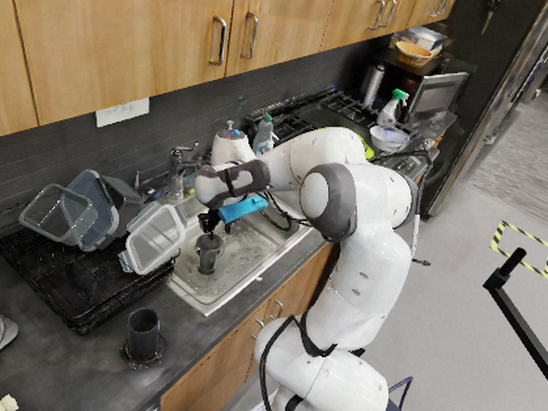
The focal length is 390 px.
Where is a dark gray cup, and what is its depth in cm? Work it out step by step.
Position in the image: (143, 326)
Edges: (137, 368), (153, 310)
Size in pixels = √((153 - 137)² + (368 - 310)²) = 60 px
Actual size ≈ 14.1 cm
Distance = focal length · actual size / size in pixels = 390 · 14.1 / 60 = 91.7 cm
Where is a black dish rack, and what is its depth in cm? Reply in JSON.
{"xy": [75, 300], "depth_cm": 96.2}
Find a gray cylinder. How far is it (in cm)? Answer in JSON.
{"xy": [207, 251], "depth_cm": 121.3}
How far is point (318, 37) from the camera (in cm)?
125.7
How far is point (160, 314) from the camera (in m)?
1.02
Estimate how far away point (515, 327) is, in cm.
91.3
